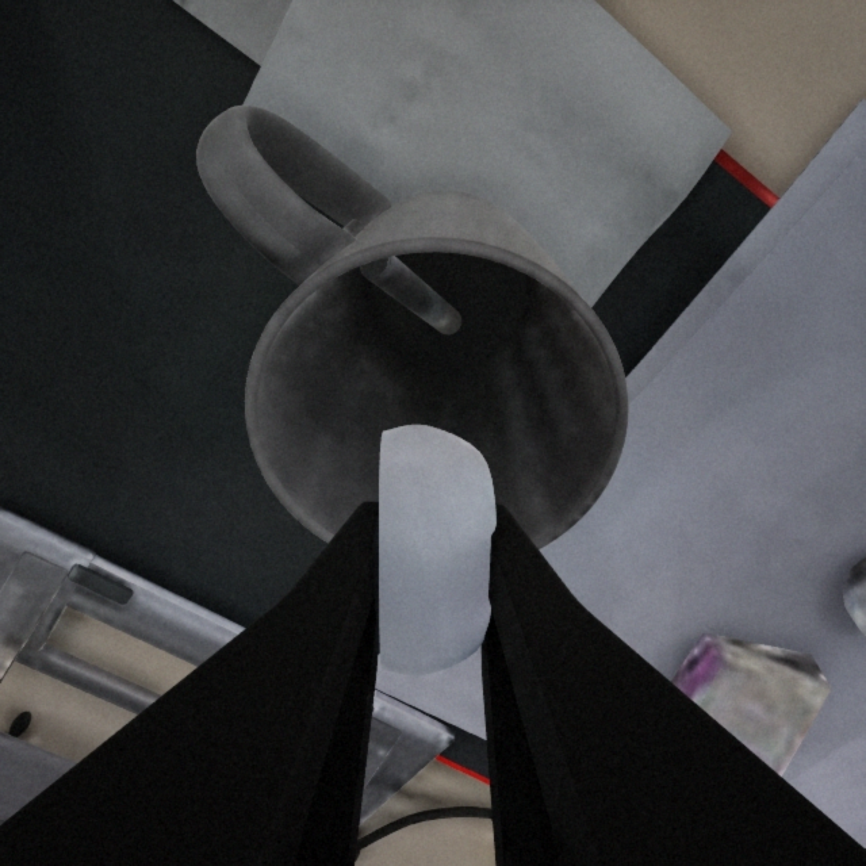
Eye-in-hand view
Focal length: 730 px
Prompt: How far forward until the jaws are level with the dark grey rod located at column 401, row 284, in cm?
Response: 9.5

